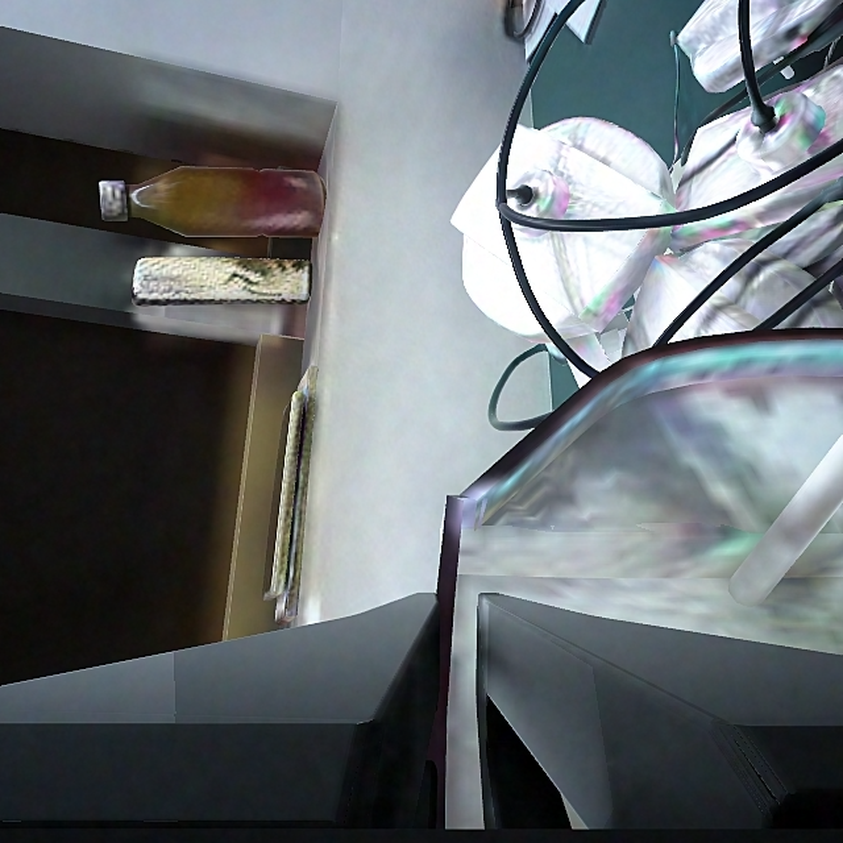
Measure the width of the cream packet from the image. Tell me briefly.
roughly 4 cm
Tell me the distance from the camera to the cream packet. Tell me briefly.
About 66 cm.
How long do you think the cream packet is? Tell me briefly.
I'd guess 15 cm.
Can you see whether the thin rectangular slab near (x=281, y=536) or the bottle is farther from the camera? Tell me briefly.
Probably the bottle.
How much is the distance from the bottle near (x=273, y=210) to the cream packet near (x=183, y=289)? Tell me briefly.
Around 10 cm, point to point.
